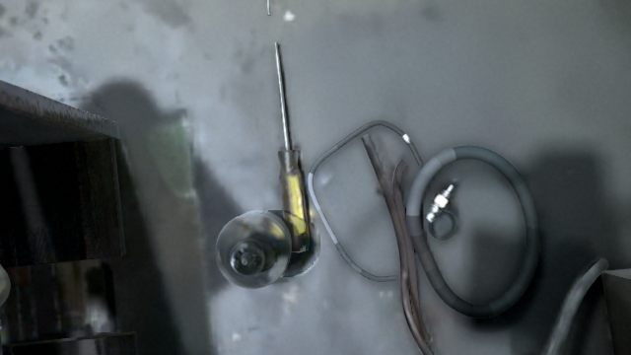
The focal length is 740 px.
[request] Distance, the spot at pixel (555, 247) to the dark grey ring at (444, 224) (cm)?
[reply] 10.9 cm.
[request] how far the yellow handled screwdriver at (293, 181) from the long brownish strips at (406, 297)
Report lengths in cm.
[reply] 15.0 cm.
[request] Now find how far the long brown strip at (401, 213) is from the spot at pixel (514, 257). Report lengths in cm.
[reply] 11.6 cm.
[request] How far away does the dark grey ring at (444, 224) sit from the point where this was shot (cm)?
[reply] 69.0 cm.
